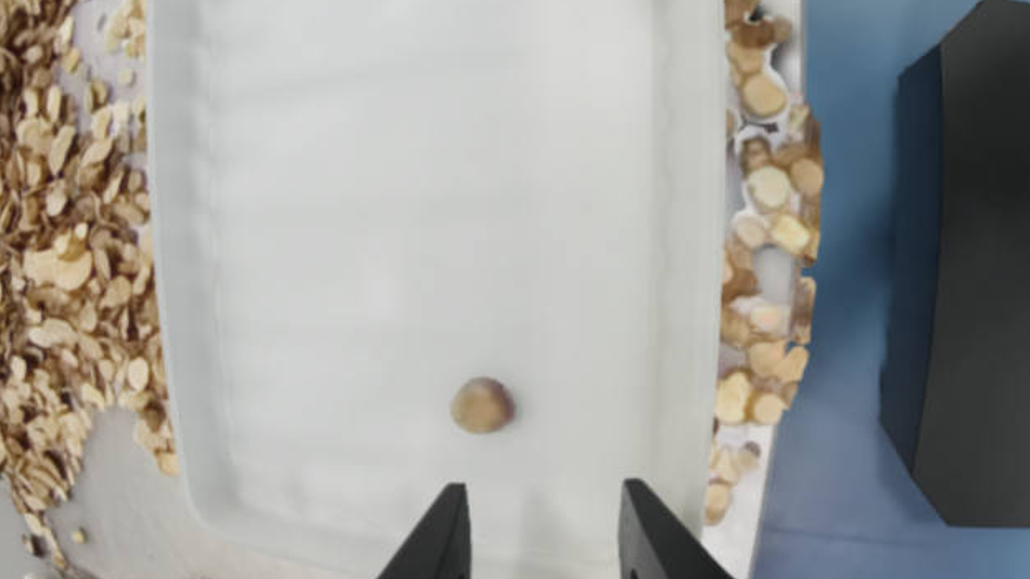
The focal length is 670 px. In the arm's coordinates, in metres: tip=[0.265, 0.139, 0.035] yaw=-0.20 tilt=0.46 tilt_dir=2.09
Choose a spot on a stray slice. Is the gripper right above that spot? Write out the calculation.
Stray slice: pixel (477, 411)
Going straight down, the gripper lands at: (586, 445)
Error right in the picture: about -0.023 m
Error up in the picture: about 0.008 m
Picture right, in the arm's axes = (cos(yaw), sin(yaw)) = (cos(-0.20), sin(-0.20)) = (0.980, -0.199)
Picture up, in the arm's axes = (-sin(yaw), cos(yaw)) = (0.199, 0.980)
Move = error right * picture right + error up * picture up = -0.023 * (0.980, -0.199) + 0.008 * (0.199, 0.980) = (-0.021, 0.012) m
New position = tip + move = (0.265, 0.139) + (-0.021, 0.012) = (0.244, 0.151) m
Distance to move = sqrt((-0.021)^2 + 0.012^2) = 0.024 m
Lined up (within 0.02 m)? 0.024 >= 0.02, so no
